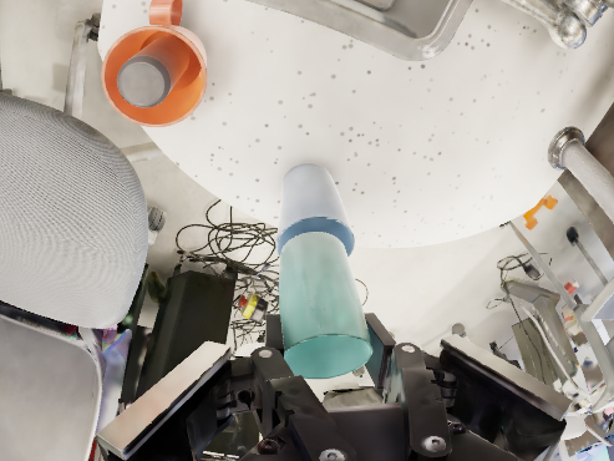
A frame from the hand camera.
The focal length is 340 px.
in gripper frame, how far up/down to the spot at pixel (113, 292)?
Down: 0.103 m.

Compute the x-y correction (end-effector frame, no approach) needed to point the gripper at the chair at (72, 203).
Left: 0.267 m, up: 0.045 m.

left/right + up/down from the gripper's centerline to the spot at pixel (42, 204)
Left: 0.313 m, up: 0.047 m.

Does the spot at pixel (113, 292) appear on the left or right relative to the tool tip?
Left.

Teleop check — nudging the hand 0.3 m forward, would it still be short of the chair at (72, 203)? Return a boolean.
False

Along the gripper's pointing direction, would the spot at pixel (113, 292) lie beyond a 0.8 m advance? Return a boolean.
False

